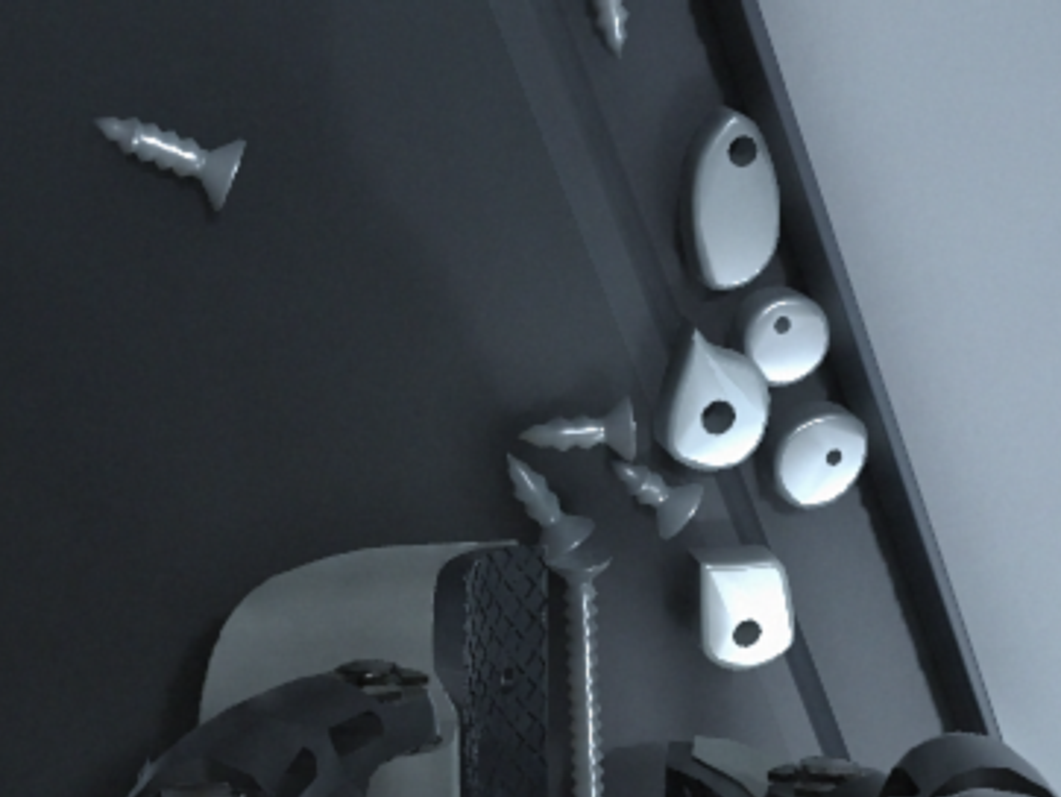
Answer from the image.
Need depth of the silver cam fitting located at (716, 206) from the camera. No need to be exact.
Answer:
I'd say 0.17 m.
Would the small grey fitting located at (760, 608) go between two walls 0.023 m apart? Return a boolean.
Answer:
true
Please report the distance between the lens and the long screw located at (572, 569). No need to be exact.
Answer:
0.18 m.
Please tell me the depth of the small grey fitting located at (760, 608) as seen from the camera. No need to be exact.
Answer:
About 0.19 m from the camera.
